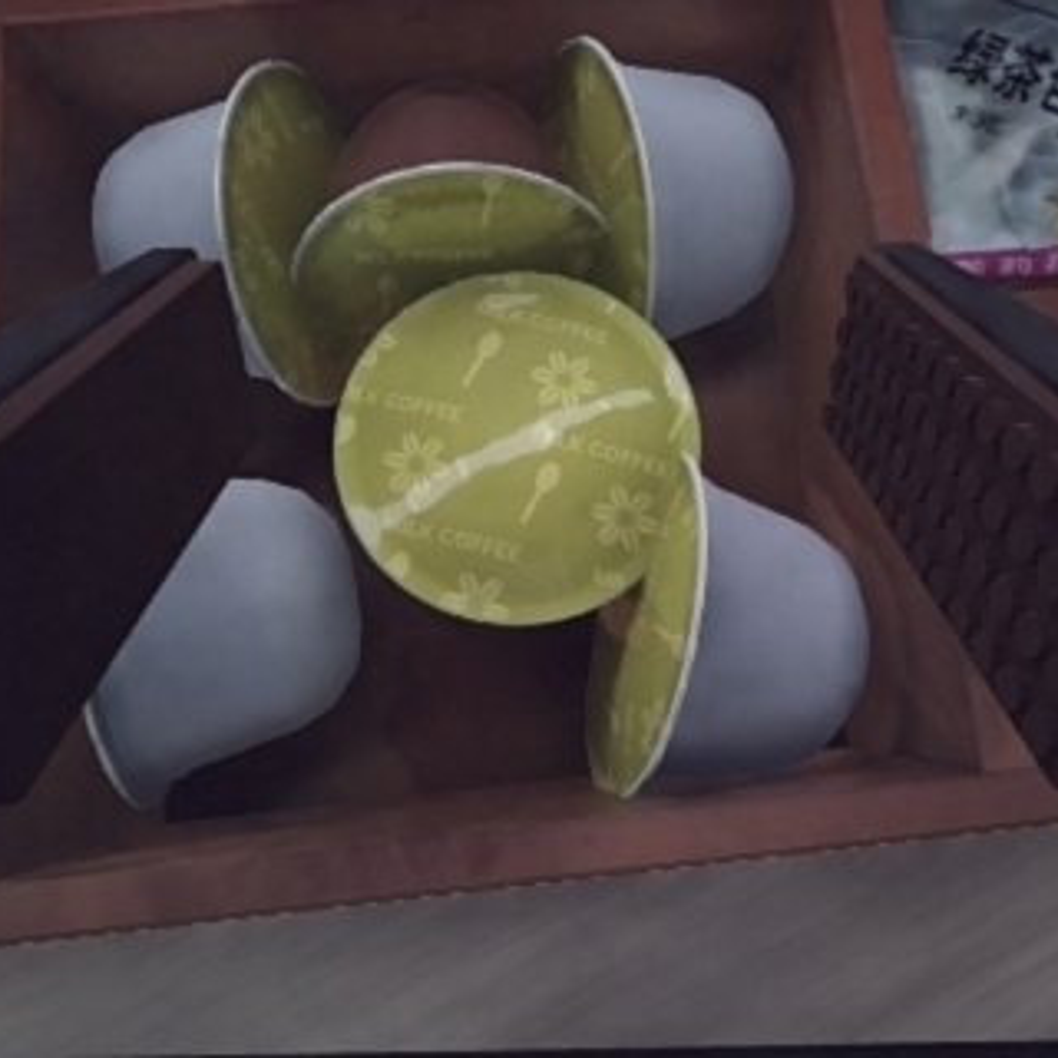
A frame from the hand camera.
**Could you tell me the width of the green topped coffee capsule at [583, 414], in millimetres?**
Close to 51 millimeters.

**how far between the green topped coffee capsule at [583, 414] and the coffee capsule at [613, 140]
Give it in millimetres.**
Around 40 millimeters.

